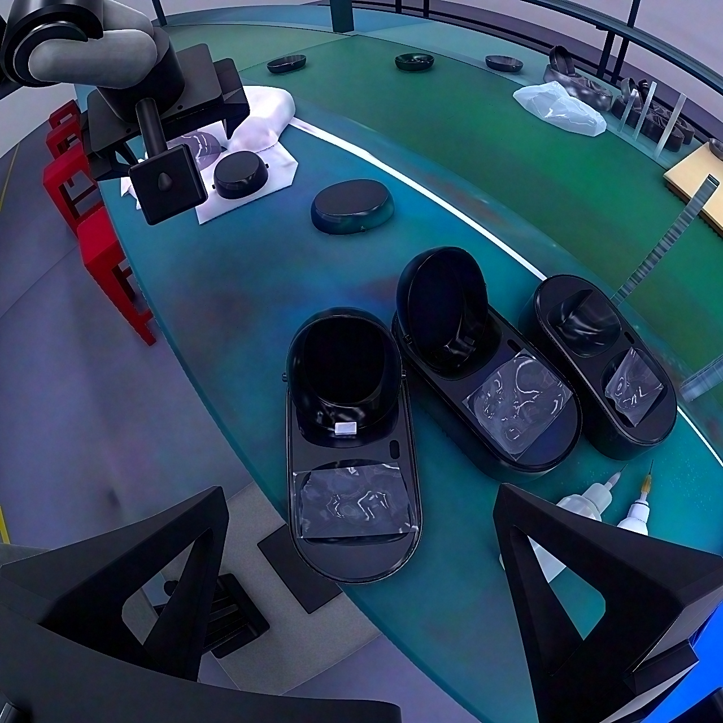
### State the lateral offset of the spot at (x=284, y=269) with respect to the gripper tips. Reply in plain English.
It comes to 7.5 centimeters to the left.

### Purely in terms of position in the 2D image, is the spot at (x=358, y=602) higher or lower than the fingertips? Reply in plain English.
The spot at (x=358, y=602) is lower in the 2D image.

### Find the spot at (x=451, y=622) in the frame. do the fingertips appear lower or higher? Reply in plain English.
In the frame, the fingertips appear higher than the spot at (x=451, y=622).

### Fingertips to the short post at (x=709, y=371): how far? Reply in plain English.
I'd put it at 34.7 centimeters.

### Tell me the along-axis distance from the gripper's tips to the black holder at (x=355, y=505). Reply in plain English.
Approximately 10.2 centimeters.

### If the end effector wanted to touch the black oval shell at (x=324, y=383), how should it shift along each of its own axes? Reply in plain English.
Measured from the fingertips in gripper coordinates, the black oval shell at (x=324, y=383) lies 2.5 centimeters to the left, 2.3 centimeters down and 15.8 centimeters forward.

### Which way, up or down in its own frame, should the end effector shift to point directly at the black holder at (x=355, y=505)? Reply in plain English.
For pointing at the black holder at (x=355, y=505), the required vertical shift in the end effector's frame is down.

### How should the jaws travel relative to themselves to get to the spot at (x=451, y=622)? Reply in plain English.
Travel 6.6 centimeters to the right, 17.1 centimeters down and 5.1 centimeters forward.

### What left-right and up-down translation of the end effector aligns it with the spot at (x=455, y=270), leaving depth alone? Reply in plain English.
Shift 7.5 centimeters to the right and 5.7 centimeters up.

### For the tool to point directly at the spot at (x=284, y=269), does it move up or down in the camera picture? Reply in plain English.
Move up in the image.

